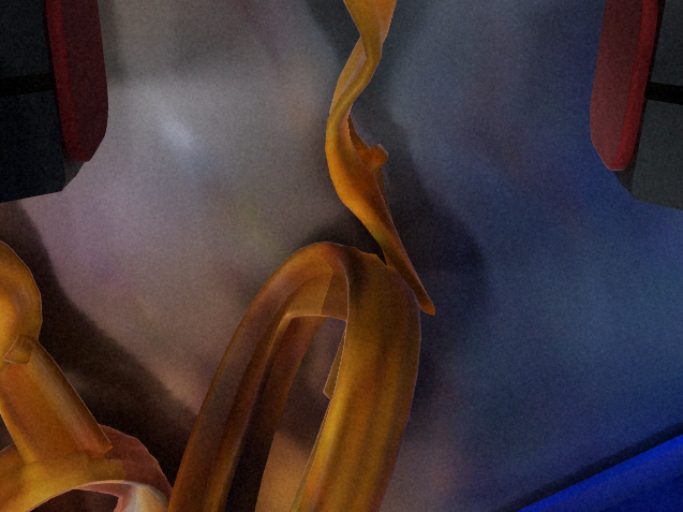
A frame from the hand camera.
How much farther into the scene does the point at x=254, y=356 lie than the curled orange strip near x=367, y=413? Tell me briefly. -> 4.4 centimeters.
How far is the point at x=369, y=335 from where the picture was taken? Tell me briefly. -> Maybe 16.5 centimeters.
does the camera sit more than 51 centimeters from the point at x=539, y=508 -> no
